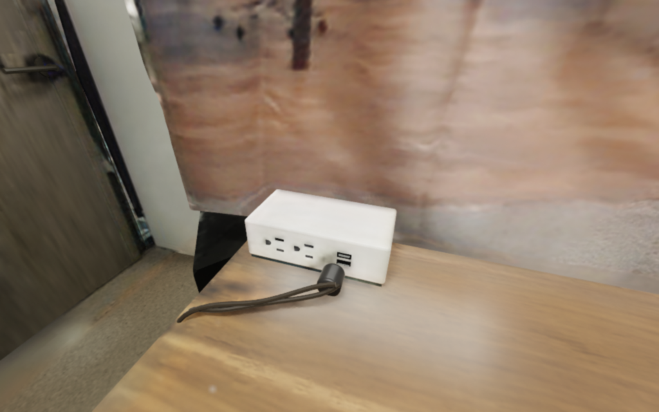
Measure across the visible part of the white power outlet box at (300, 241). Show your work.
Real span: about 13.8 cm
Edges: (246, 232), (389, 256)
Span in pixels = sqrt((389 - 246)^2 + (256 - 232)^2) = 145 px
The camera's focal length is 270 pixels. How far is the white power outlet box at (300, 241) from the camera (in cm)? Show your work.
Depth = focal length * real span / span in pixels = 270 * 13.8 / 145 = 25.7 cm
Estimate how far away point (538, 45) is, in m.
0.240
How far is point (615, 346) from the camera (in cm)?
20.8
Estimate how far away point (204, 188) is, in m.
0.401
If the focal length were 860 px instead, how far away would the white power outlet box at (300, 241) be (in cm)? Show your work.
Depth = focal length * real span / span in pixels = 860 * 13.8 / 145 = 81.8 cm
